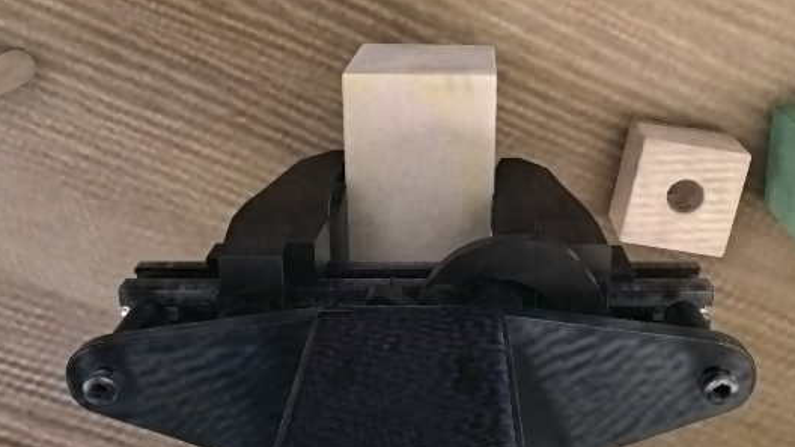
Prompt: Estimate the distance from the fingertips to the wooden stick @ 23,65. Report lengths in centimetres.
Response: approx 11.8 centimetres

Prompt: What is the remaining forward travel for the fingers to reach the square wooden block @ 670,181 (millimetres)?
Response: The square wooden block @ 670,181: 25 millimetres.

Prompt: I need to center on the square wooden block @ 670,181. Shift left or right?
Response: Pretty sure it's right.

